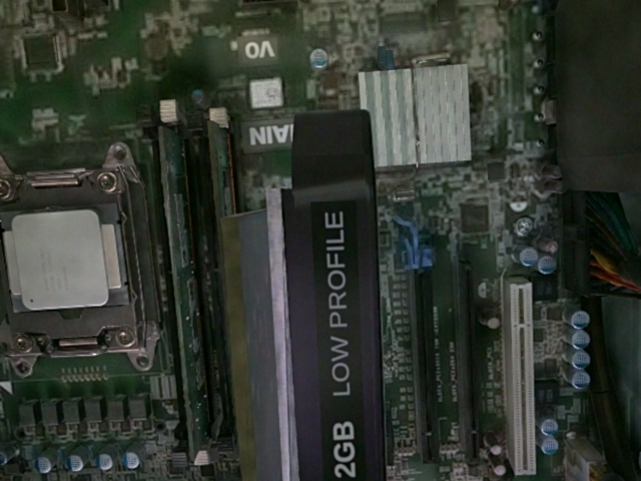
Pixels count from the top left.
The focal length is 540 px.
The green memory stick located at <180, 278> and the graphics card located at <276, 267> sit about 167 millimetres from each other.
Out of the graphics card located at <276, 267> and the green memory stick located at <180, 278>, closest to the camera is the graphics card.
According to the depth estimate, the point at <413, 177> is 236 millimetres from the camera.
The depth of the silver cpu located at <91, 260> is 233 millimetres.
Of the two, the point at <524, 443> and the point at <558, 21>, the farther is the point at <524, 443>.
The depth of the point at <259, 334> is 65 millimetres.
